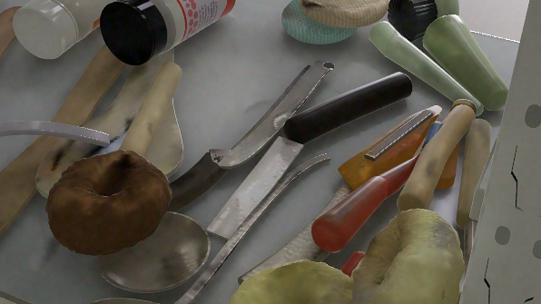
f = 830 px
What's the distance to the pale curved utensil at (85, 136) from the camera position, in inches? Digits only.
25.9
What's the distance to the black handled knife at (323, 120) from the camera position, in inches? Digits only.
26.9
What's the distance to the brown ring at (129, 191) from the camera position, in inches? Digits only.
22.3
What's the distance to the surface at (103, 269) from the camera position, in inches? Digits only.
22.4
